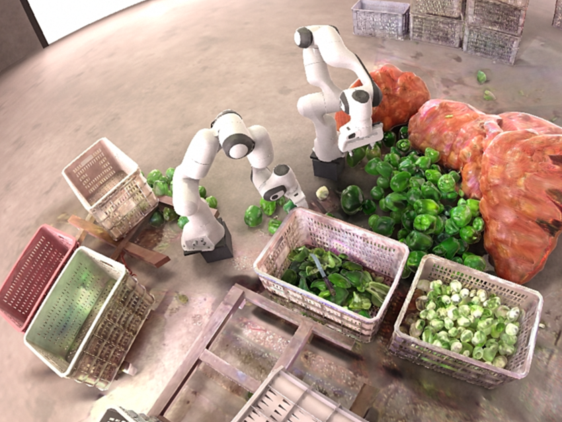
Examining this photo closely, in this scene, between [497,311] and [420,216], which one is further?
[420,216]

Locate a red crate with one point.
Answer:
(53, 236)

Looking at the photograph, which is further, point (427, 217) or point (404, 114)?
point (404, 114)

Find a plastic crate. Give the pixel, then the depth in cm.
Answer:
(297, 229), 157.7 cm

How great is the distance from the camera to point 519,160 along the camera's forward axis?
48.01 inches

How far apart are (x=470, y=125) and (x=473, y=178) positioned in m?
0.301

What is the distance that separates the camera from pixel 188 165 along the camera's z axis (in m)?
1.267

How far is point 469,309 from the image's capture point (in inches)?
45.57

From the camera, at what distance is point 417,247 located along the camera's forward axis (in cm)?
143.6

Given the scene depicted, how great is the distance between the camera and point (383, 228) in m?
1.560

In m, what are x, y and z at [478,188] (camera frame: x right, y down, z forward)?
(0.959, -0.103, 1.501)

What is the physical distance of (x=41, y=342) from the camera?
48.48 inches

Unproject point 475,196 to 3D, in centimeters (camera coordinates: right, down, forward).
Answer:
(94.1, -6.5, 150.6)

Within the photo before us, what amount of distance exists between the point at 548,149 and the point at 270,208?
4.550ft

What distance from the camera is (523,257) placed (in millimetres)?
1271

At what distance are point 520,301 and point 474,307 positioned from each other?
218 millimetres

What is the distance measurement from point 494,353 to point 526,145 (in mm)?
882

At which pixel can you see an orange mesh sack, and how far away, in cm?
(511, 163), 123.0 cm

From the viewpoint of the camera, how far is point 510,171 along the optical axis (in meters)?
1.223
